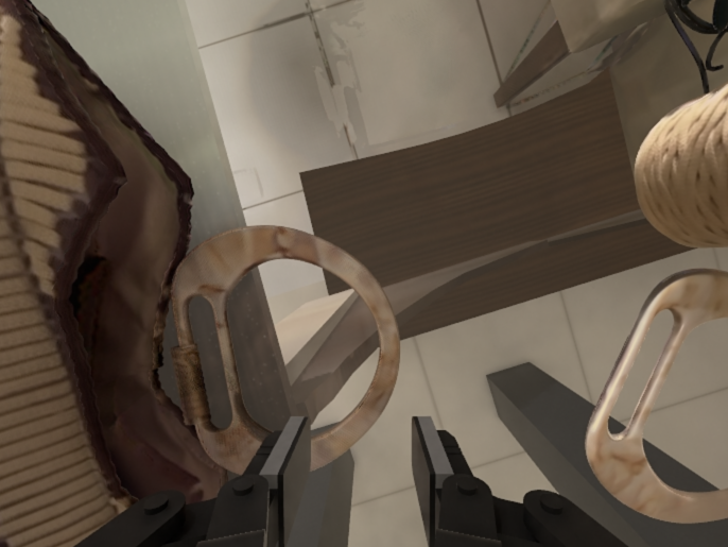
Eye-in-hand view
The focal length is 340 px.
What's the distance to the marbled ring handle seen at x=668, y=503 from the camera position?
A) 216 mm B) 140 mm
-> A
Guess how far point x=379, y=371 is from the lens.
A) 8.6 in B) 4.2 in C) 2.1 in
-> A
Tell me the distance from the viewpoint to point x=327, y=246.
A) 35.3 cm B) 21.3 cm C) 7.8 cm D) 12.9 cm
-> B
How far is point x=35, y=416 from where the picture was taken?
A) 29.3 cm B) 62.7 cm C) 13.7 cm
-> C
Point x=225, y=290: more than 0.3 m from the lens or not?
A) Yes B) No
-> B
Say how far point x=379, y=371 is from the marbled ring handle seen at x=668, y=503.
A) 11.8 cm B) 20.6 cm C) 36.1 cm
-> B
